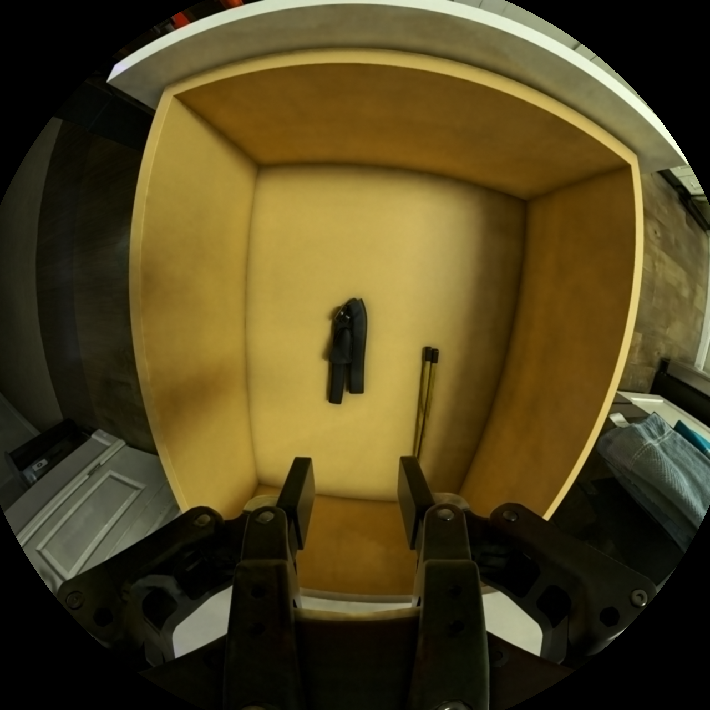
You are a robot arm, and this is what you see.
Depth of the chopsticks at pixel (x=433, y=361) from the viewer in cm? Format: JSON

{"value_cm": 32.0}

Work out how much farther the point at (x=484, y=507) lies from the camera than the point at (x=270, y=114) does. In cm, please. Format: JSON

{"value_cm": 15.3}

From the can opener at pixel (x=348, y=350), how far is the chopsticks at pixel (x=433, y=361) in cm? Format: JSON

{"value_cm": 10.7}

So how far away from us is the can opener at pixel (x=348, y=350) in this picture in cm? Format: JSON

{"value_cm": 30.9}

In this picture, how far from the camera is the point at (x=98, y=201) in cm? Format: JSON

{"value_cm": 66.7}

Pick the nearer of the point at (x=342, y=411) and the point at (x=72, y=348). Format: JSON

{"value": "point at (x=342, y=411)"}

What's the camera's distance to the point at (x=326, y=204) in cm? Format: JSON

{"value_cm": 27.9}

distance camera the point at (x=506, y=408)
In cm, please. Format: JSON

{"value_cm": 30.6}

